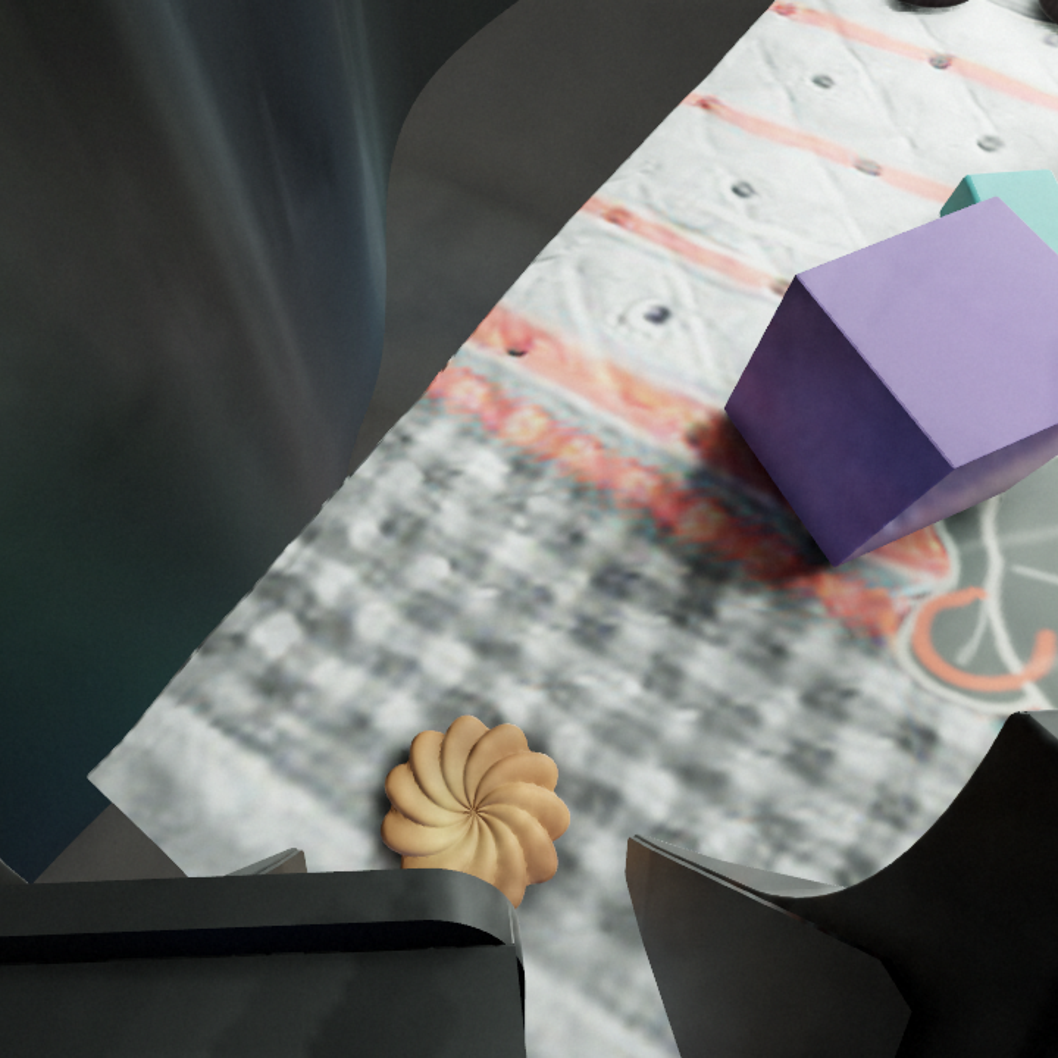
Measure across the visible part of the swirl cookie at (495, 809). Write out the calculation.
True size ≈ 4.6 cm
Edge pixels: (389, 771), (562, 834)
Apparent size = √((562 − 389)² + (834 − 771)²) = 184 px
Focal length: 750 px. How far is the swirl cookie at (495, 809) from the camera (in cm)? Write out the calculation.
Depth = focal length × true size ÷ apparent size = 750 × 4.6 ÷ 184 = 18.7 cm
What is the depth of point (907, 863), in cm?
6.2
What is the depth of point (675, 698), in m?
0.20
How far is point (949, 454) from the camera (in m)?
0.16
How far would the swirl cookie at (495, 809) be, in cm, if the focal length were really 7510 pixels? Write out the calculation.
Depth = focal length × true size ÷ apparent size = 7510 × 4.6 ÷ 184 = 187.8 cm
